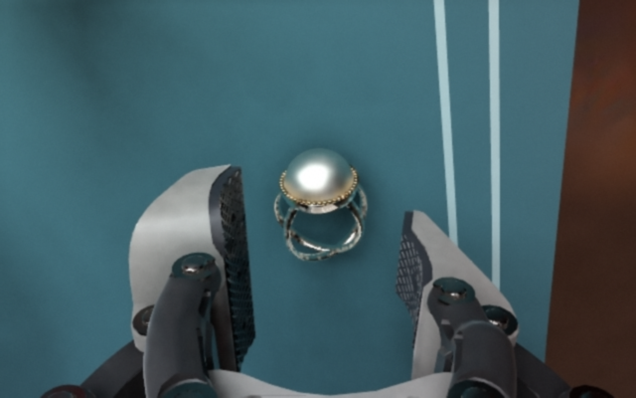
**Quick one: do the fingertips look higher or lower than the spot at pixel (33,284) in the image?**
higher

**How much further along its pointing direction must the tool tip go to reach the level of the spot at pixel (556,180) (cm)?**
roughly 2.4 centimeters

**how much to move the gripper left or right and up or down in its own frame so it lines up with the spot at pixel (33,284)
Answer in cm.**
11.4 centimeters to the left; 4.3 centimeters down

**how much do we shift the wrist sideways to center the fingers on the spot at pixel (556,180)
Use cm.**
8.2 centimeters to the right

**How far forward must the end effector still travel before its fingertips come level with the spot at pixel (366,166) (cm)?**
roughly 2.4 centimeters

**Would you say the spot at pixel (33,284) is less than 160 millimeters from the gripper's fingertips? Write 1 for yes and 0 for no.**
1

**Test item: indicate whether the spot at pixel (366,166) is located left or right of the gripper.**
right

